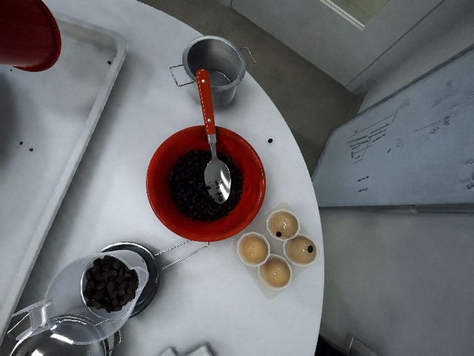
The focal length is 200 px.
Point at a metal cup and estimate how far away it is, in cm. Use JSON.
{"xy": [216, 53], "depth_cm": 34.1}
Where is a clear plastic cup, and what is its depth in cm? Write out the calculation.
Location: (87, 321)
Edge pixels: (56, 274), (112, 334)
Span in the image = sqrt((112 - 56)^2 + (334 - 274)^2) = 82 px
Physical span ≈ 8.3 cm
Distance = focal length * physical span / span in the image = 200 * 8.3 / 82 = 20.2 cm
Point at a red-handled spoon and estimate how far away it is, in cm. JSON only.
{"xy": [217, 166], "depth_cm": 31.3}
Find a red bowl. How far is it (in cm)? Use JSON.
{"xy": [252, 208], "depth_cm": 29.0}
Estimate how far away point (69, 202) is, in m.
0.291
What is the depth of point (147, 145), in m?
0.328
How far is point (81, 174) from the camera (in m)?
0.301
